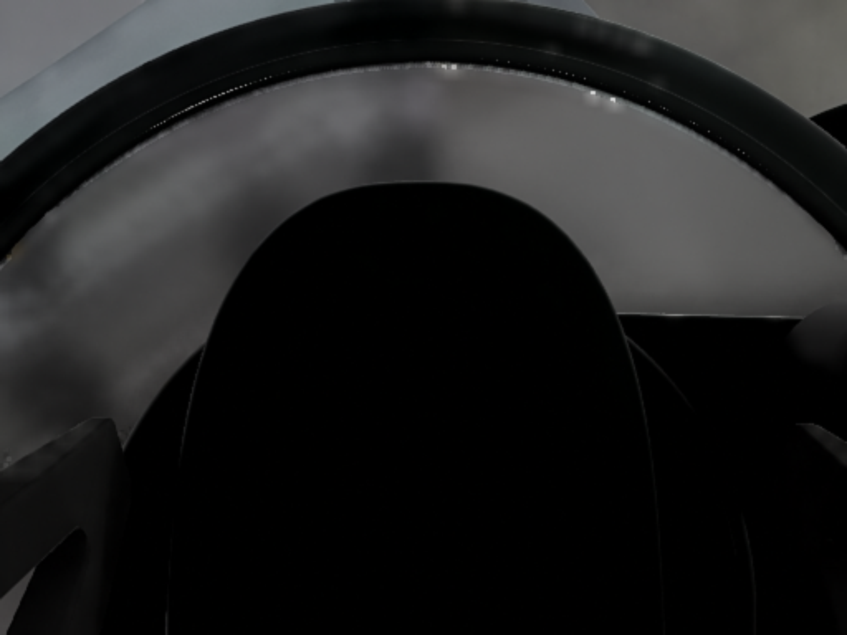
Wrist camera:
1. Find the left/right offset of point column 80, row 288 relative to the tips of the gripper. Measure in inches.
2.7 in left
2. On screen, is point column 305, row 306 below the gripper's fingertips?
No
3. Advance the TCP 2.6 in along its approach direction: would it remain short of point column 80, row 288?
No
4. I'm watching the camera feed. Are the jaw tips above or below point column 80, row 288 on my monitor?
Below
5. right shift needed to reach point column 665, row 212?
Yes
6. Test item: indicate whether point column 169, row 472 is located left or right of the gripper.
Left
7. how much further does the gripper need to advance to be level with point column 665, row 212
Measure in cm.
~5.8 cm
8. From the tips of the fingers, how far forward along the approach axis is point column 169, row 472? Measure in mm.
~10 mm
